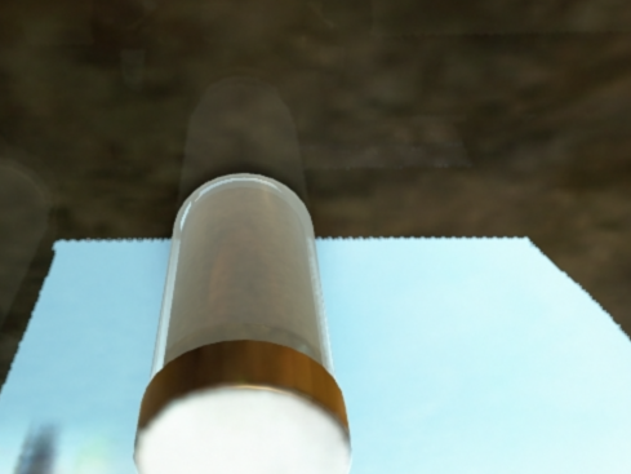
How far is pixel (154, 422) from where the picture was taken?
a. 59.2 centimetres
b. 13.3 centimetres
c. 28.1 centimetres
b
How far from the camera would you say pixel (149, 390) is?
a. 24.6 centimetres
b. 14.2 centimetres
b
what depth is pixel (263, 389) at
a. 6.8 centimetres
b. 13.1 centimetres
b
